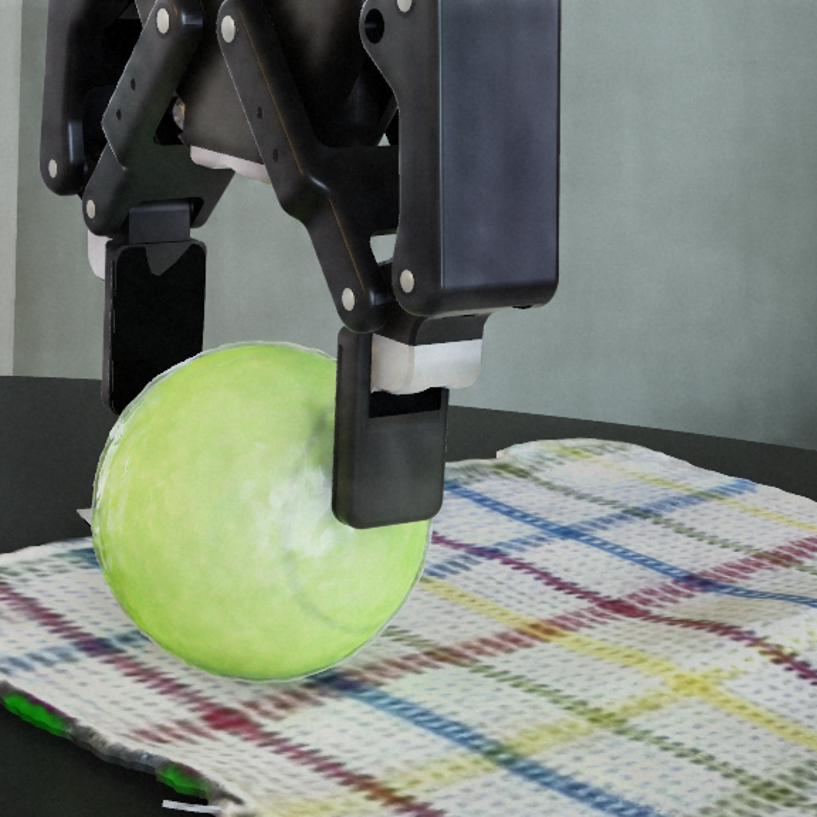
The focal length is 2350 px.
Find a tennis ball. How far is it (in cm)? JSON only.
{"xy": [254, 429], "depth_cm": 44.7}
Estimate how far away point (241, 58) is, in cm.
43.3
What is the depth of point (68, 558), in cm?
54.1
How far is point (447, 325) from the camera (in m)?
0.41
